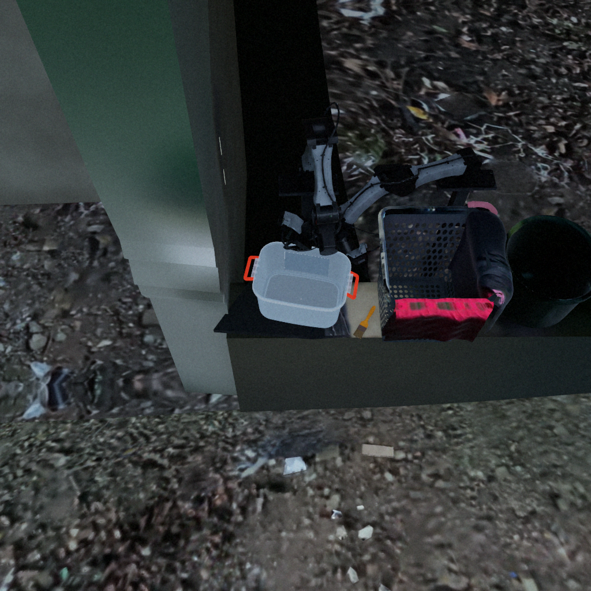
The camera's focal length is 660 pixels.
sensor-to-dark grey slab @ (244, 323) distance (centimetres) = 224
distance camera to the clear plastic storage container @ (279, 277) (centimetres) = 233
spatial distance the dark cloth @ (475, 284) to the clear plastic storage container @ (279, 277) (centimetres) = 68
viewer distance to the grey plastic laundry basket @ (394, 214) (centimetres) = 205
